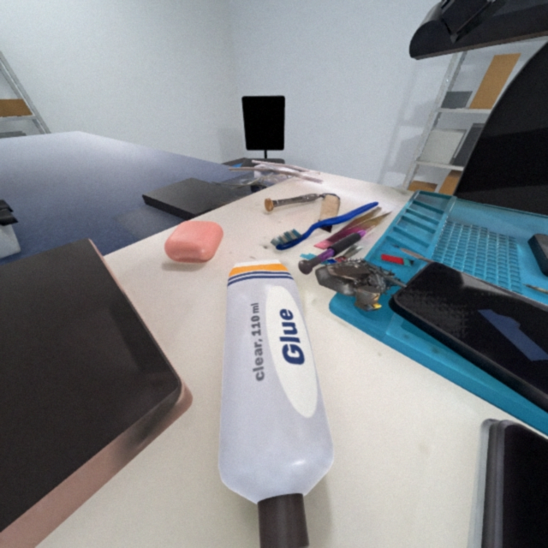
Of the black phone at (491, 332) and point (449, 245), the one in front from the camera's view is the black phone at (491, 332).
The depth of point (57, 498) is 0.074 m.
The estimated depth of the pink eraser at (187, 245) from the camera is 0.192 m.
Point (55, 376) is at a depth of 0.101 m.
